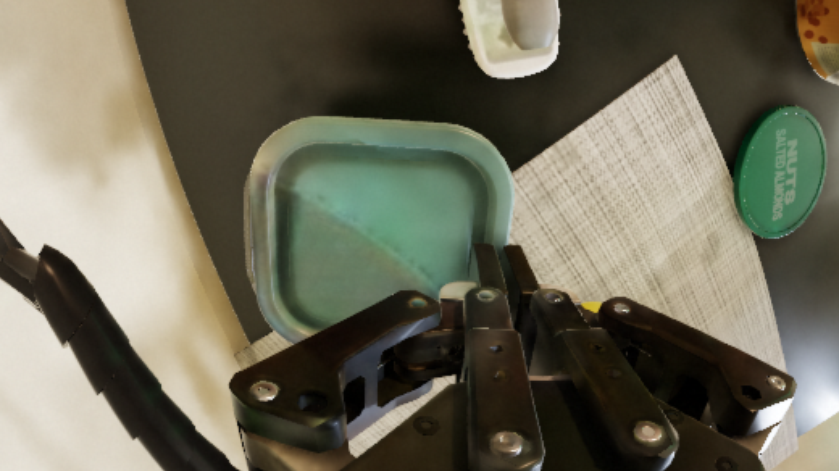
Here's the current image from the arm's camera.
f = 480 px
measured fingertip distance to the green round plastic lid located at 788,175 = 22.7 centimeters
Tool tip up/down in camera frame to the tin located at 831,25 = Up
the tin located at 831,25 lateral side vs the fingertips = Right
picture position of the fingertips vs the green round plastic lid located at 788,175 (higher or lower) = Lower
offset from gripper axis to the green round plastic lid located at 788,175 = 21.1 centimeters right and 1.5 centimeters up
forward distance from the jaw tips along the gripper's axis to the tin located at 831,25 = 5.8 centimeters
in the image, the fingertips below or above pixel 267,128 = Below
